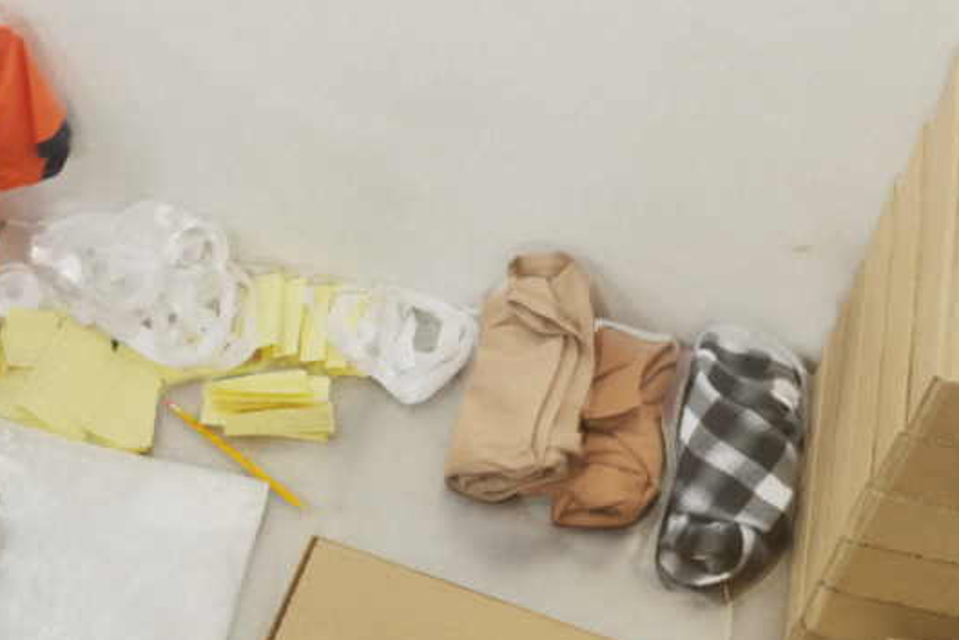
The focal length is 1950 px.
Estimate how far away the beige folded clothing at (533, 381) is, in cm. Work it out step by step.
True size ≈ 26.1 cm
Edges: (503, 503), (566, 250)
Size in the image = √((566 − 503)² + (503 − 250)²) = 261 px
Depth = focal length × true size ÷ size in the image = 1950 × 26.1 ÷ 261 = 195.0 cm
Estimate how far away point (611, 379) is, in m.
1.949
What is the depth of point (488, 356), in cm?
196.9
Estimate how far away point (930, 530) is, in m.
1.607
